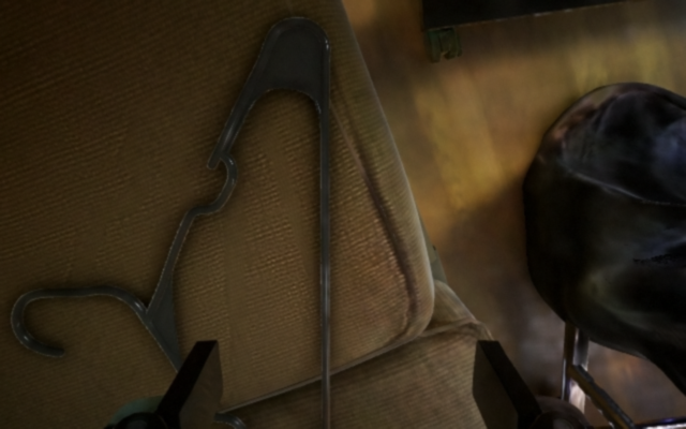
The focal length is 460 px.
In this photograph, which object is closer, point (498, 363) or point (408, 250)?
point (498, 363)

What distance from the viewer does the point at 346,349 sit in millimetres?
358

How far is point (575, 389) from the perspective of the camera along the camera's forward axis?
76.2 centimetres

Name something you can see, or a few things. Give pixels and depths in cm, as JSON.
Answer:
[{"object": "black clothes hanger", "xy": [300, 54], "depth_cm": 28.8}]

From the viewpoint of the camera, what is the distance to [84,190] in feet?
1.051

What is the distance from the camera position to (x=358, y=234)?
1.071 ft

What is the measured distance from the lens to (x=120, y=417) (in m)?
0.119

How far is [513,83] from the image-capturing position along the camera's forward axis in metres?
0.770

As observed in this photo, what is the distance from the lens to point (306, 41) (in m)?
0.287

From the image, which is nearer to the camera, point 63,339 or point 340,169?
point 340,169

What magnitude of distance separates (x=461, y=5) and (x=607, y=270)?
0.400 metres

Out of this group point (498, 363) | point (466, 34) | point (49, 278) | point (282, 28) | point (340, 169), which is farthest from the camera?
point (466, 34)

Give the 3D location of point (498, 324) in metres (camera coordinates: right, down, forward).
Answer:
(0.297, 0.209, 0.874)

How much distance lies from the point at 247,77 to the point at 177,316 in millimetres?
183

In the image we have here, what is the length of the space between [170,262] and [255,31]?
6.48 inches

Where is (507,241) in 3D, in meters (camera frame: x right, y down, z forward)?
(0.300, 0.050, 0.836)

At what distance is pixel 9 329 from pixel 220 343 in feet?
0.523

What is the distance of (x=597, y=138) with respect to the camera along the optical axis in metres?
0.715
